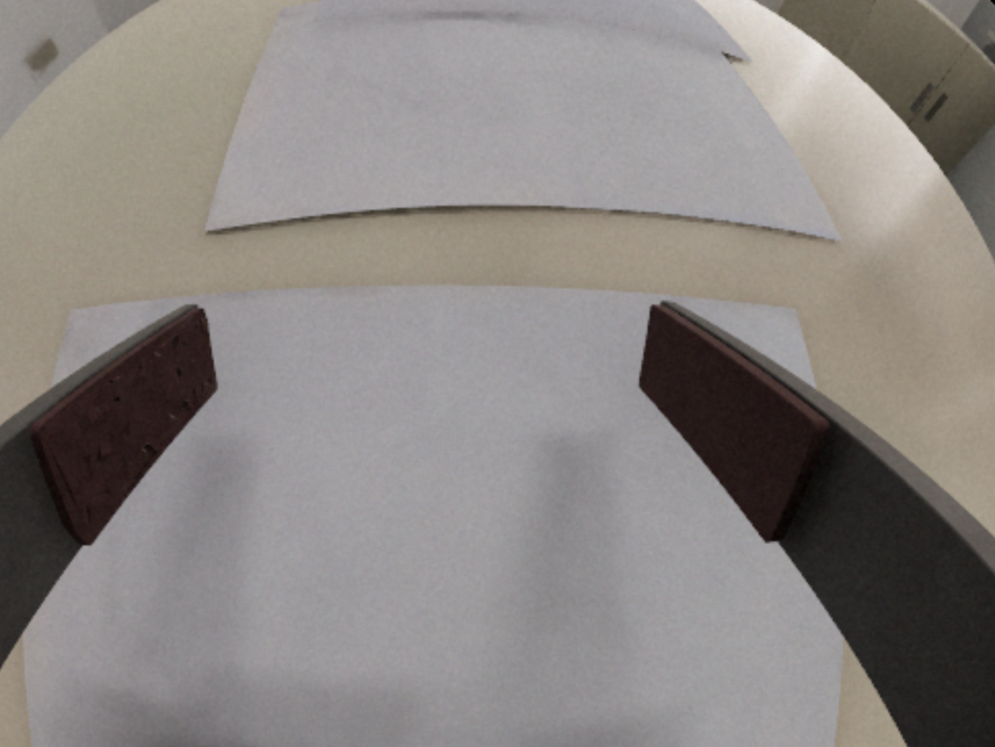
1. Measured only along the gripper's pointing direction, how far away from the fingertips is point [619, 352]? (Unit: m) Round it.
0.04m
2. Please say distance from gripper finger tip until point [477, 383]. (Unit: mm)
46mm
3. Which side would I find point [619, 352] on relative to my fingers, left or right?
right
